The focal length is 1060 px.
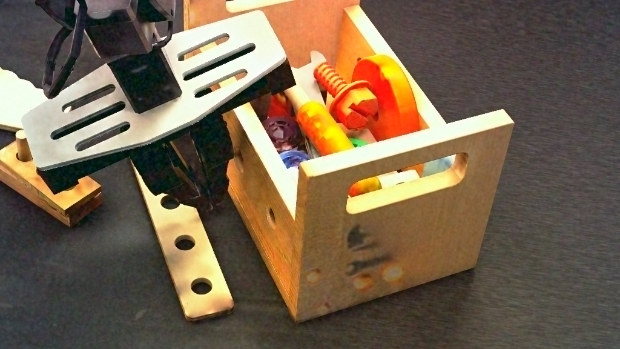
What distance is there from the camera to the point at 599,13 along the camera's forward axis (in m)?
0.884

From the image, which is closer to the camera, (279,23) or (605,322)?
(605,322)

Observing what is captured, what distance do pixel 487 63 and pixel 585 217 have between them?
0.165m

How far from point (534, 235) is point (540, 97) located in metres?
0.141

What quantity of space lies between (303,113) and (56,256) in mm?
179

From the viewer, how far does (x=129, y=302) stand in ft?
2.115

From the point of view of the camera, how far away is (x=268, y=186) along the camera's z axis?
63.4cm

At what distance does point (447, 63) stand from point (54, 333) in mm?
372

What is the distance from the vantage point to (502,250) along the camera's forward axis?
69.5cm

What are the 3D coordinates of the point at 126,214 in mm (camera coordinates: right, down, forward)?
(-120, 26, 693)

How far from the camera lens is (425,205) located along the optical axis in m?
0.612

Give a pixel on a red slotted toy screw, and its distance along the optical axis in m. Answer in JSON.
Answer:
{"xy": [354, 107], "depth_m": 0.682}

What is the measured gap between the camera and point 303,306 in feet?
2.071

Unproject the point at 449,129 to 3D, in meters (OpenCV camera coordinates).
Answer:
(0.077, -0.024, 0.584)

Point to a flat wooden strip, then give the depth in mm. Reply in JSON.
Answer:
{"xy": [205, 270], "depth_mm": 658}

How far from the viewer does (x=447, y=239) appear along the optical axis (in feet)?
2.116

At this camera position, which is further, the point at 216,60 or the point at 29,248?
the point at 29,248

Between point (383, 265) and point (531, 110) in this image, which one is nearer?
point (383, 265)

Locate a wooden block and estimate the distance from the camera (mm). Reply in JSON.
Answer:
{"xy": [96, 202], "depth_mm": 692}

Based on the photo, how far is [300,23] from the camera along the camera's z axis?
0.738 meters
